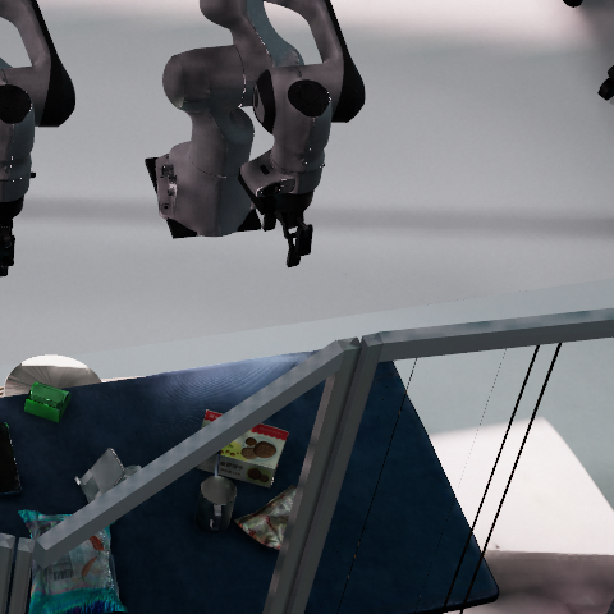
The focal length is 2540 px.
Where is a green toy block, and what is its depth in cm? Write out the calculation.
Position in the image: (39, 395)
Edges: (26, 395), (65, 408)
Apparent size = √((65 − 26)² + (408 − 395)²) = 41 px
Real size ≈ 7.2 cm
Distance = focal length × real size / apparent size = 2540 × 7.2 / 41 = 446.0 cm
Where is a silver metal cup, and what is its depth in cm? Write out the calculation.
Position in the image: (207, 516)
Edges: (199, 489), (236, 496)
Apparent size = √((236 − 199)² + (496 − 489)²) = 38 px
Real size ≈ 6.5 cm
Distance = focal length × real size / apparent size = 2540 × 6.5 / 38 = 434.5 cm
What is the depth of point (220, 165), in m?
4.535
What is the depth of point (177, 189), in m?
4.613
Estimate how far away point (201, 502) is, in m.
4.390
